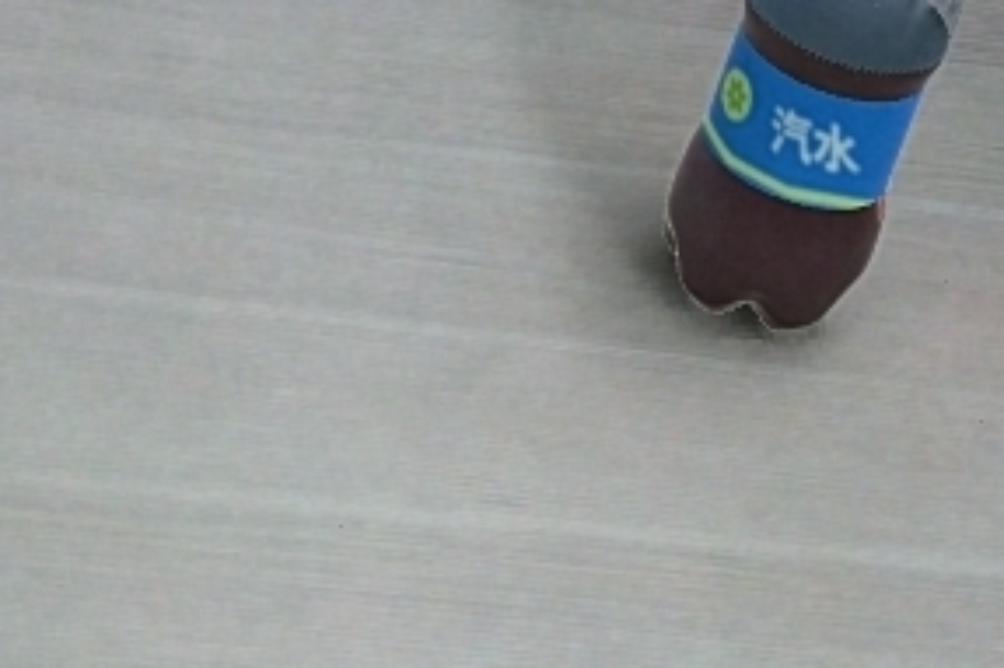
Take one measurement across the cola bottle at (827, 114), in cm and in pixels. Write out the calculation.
Physical span ≈ 5.6 cm
Opposite edges: (721, 75), (903, 143)
Span in the image = √((903 - 721)² + (143 - 75)²) = 194 px
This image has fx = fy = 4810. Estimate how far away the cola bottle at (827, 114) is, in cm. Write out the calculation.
Distance = focal length · physical span / span in the image = 4810 · 5.6 / 194 = 138.8 cm
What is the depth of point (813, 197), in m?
1.376
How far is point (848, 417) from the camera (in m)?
1.392
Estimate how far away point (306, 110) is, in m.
1.437
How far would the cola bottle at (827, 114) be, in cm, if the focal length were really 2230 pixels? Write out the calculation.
Distance = focal length · physical span / span in the image = 2230 · 5.6 / 194 = 64.4 cm
